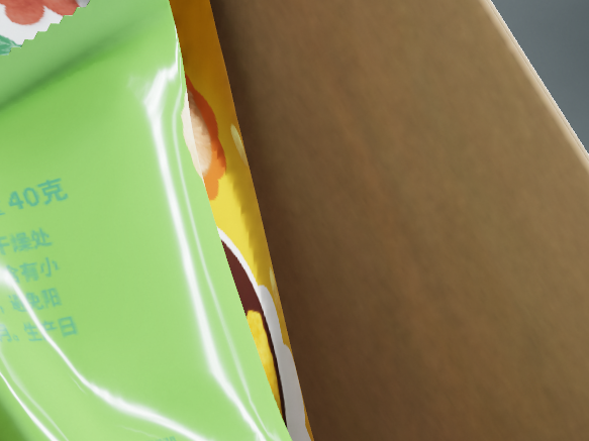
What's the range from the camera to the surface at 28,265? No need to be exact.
46 cm
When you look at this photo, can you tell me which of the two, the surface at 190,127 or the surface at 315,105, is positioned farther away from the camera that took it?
the surface at 315,105
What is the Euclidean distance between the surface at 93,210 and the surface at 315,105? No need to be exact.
14 cm
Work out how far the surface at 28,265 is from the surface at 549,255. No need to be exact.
16 cm
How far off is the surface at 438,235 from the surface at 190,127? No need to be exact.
11 cm
